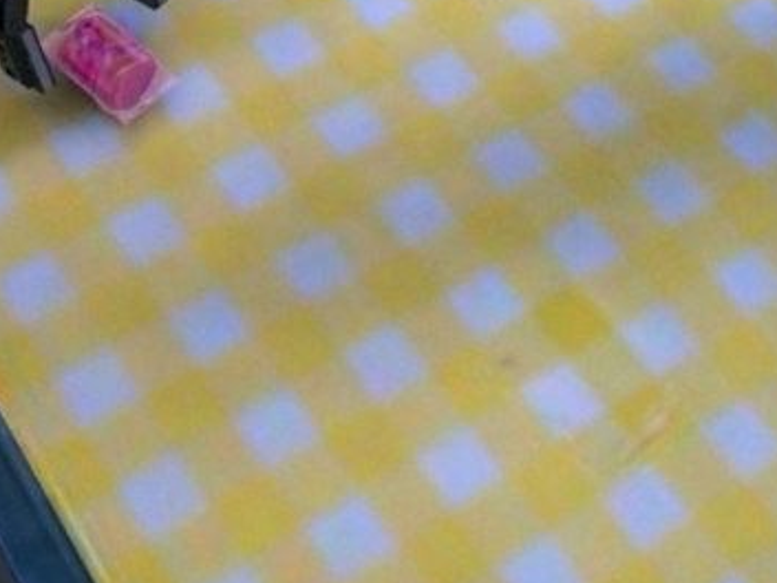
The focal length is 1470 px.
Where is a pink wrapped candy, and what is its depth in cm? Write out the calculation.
Location: (98, 67)
Edges: (84, 88), (132, 37)
Size in the image = √((132 − 84)² + (88 − 37)²) = 70 px
Actual size ≈ 3.2 cm
Distance from the camera = focal length × actual size / size in the image = 1470 × 3.2 / 70 = 67.2 cm
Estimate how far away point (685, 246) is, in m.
0.669
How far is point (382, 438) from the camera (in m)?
0.607
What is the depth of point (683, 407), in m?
0.625
